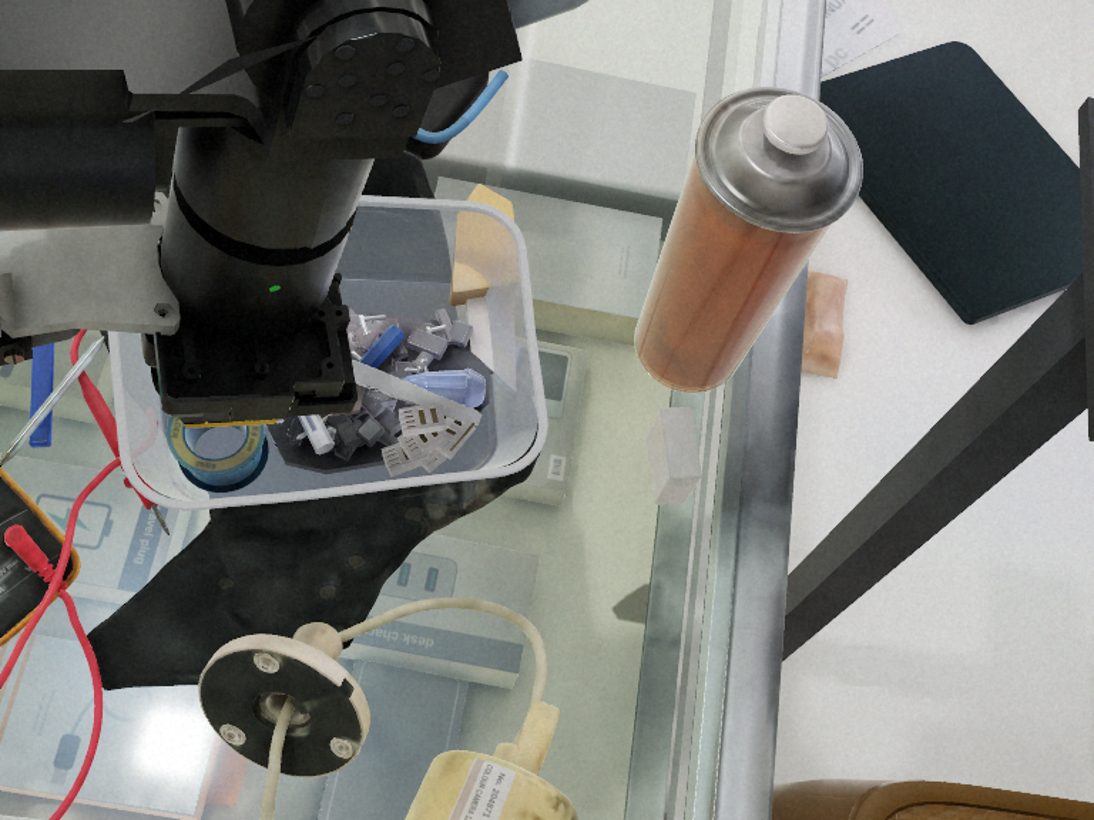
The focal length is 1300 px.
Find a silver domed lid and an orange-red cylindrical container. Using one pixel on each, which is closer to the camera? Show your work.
Silver domed lid: pixel (804, 153), depth ≈ 47.7 cm
Orange-red cylindrical container: pixel (702, 325), depth ≈ 56.6 cm
Compare the depths: 47.7 < 56.6
Closer to the camera: silver domed lid
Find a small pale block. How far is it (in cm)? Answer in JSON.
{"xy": [668, 440], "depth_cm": 58.2}
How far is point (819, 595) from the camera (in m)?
1.18
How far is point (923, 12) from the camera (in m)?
1.84
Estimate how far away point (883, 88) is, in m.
1.75
